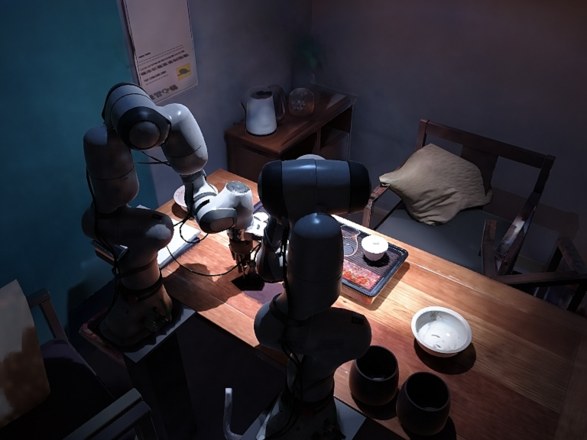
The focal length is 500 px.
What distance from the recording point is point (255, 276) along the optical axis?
1687 mm

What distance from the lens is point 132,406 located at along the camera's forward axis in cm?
137.7

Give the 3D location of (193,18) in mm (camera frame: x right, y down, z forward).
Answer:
(-406, -819, 2034)

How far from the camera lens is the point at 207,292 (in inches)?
64.52

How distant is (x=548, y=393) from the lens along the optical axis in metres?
1.35

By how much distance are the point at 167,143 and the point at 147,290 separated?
18.31 inches

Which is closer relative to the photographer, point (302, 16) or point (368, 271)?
point (368, 271)

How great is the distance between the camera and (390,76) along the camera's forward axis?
102.64 inches

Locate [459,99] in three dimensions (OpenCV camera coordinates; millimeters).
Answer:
(813, -589, 2447)

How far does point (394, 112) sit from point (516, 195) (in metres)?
0.76

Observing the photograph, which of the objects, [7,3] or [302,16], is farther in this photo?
[302,16]

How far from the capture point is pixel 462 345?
1.43 m

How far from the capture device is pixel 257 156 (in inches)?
95.22

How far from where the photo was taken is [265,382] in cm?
215.2

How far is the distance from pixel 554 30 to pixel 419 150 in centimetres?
72.1

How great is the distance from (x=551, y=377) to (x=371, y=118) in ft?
5.79

